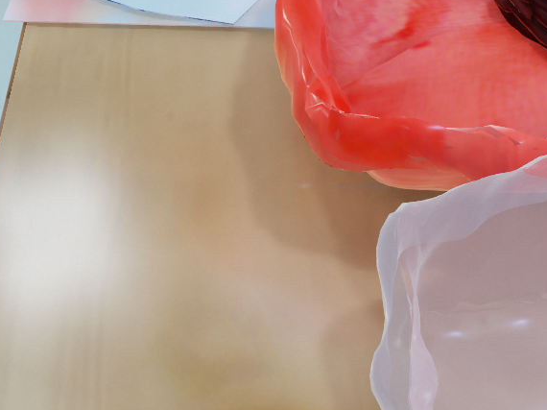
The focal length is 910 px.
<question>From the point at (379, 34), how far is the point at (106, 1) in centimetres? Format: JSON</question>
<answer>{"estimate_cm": 12.5}</answer>
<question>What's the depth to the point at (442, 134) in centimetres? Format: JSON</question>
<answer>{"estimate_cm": 27.2}</answer>
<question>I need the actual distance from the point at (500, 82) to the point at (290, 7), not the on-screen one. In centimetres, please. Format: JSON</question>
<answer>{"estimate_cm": 10.1}</answer>
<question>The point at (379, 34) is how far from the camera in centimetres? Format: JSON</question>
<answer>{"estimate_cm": 38.8}</answer>
